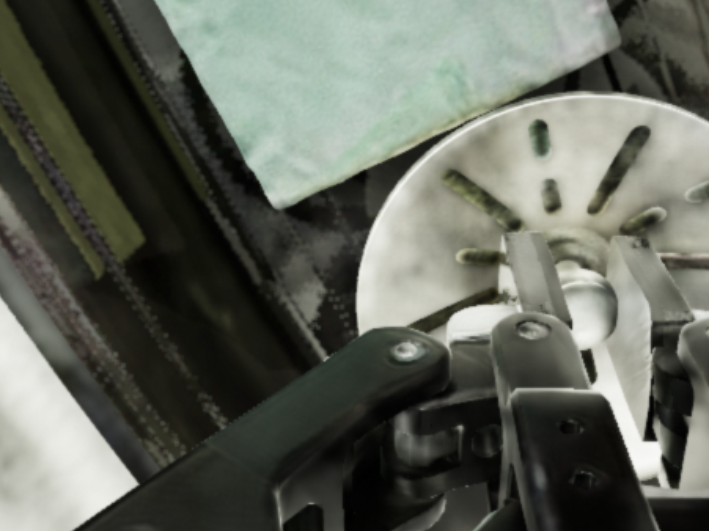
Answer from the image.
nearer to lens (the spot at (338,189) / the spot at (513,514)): The spot at (513,514).
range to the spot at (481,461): 12.5 cm.
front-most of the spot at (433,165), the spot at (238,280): The spot at (433,165).
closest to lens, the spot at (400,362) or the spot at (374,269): The spot at (400,362).
